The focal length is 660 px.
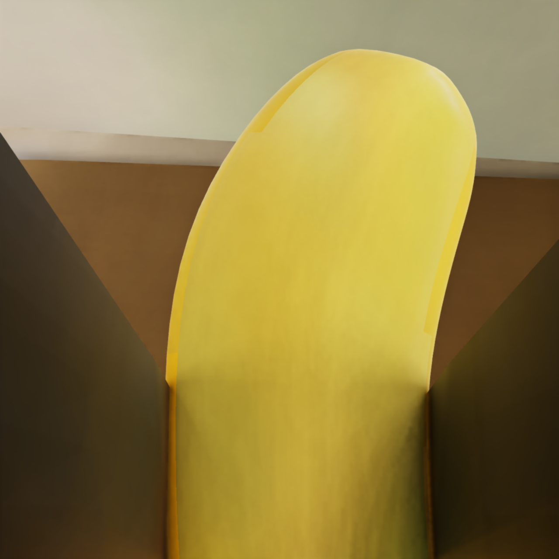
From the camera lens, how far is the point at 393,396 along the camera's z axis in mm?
69

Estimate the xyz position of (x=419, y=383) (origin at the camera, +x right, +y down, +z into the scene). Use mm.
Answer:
(15, 11, 72)

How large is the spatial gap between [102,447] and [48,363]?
0.013 m

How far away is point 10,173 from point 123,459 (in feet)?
0.094

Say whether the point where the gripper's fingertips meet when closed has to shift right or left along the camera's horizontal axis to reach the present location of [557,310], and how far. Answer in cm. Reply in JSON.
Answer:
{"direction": "right", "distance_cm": 1.7}

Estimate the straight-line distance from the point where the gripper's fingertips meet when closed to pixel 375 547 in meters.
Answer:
0.021

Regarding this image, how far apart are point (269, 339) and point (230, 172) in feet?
0.069

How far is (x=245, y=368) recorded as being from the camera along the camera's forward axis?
0.066m

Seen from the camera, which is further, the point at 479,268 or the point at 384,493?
the point at 479,268

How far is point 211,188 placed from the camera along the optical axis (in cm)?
7.7

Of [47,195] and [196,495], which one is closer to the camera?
[196,495]

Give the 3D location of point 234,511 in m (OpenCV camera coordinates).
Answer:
(-0.004, 0.023, 0.065)

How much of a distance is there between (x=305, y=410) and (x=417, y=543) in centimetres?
2.0

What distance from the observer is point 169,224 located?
169 millimetres

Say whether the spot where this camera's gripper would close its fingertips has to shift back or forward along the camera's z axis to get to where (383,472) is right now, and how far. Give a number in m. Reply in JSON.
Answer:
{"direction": "back", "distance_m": 0.017}

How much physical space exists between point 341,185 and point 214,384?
0.080 ft

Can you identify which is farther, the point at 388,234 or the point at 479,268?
the point at 479,268

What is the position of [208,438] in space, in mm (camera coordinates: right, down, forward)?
(-7, 16, 67)

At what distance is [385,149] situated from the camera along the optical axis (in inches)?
2.77

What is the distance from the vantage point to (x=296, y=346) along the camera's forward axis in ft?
0.213

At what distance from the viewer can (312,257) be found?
0.218 feet

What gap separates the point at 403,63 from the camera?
7.7 cm

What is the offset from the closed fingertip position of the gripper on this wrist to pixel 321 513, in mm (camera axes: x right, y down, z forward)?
(3, 1, -21)

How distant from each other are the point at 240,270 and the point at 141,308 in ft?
0.329

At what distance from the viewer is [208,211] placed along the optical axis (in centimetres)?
7.4
